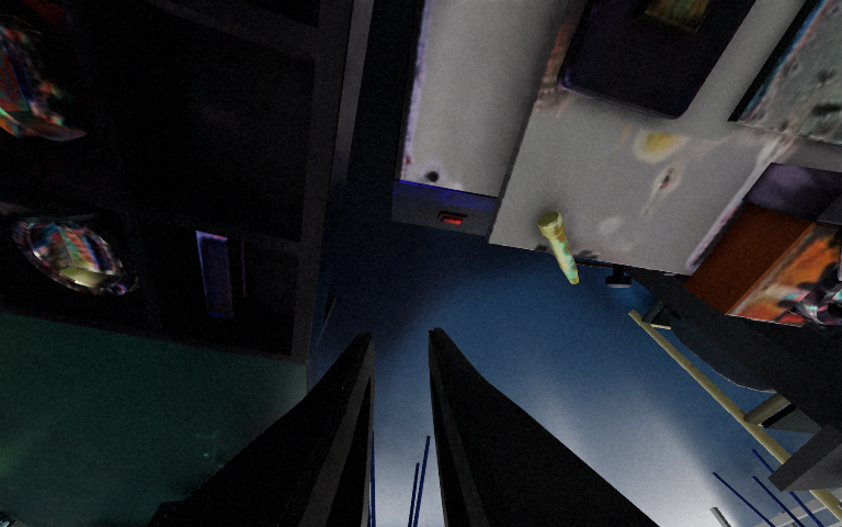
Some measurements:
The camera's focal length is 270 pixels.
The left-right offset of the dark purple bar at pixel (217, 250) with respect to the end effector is 8.3 centimetres left.
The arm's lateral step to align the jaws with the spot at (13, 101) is 13.5 centimetres left.
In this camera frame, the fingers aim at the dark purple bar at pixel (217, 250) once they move up.
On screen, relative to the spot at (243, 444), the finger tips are higher.
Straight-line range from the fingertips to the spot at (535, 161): 12.0 centimetres.
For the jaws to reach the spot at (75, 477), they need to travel 33.0 centimetres left, 24.1 centimetres down and 7.9 centimetres forward.
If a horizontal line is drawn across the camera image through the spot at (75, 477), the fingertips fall above it.
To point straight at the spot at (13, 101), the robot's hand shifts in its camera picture up.
